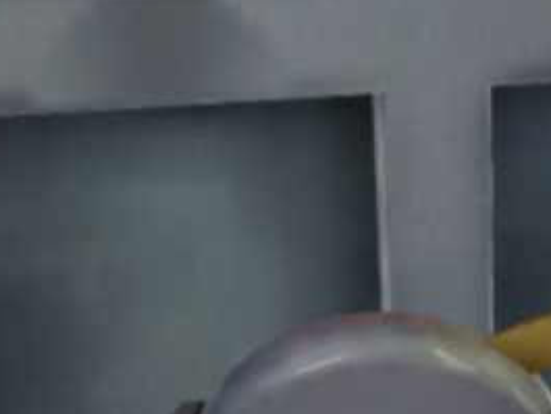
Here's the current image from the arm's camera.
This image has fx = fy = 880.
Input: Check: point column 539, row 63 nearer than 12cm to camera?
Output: no
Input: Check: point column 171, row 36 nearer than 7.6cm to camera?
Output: no
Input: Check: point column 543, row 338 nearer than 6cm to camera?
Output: no
